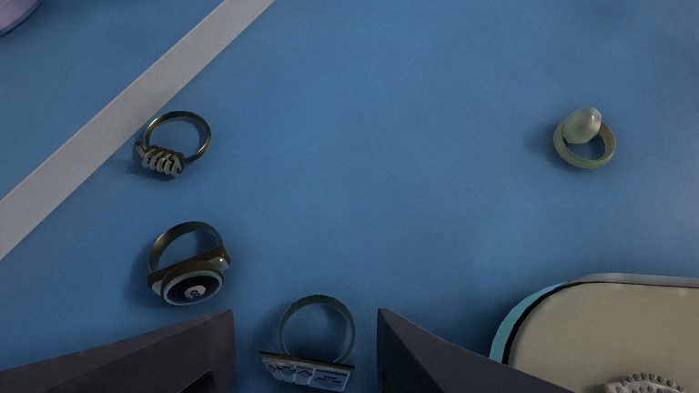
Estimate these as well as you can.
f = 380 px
> Order the ring seen at (290, 366) and pixel (450, 349) by distance to the camera: which is closest?
Going with pixel (450, 349).
> From the camera's point of view, is pixel (90, 55) more than 7.7 inches away? Write 1 for yes and 0 for no.
0
> How far away from the viewer does pixel (5, 0) sit?
4.3 inches, roughly.
> Pixel (646, 115) is how far from pixel (450, 349)?
4.7 inches
> Check whether the distance from the camera to pixel (522, 341) exceeds 1 inch. Write 1 for yes and 0 for no.
1
> What's the straight distance from pixel (25, 219) over to the ring seen at (290, 366)?
roughly 3.4 inches
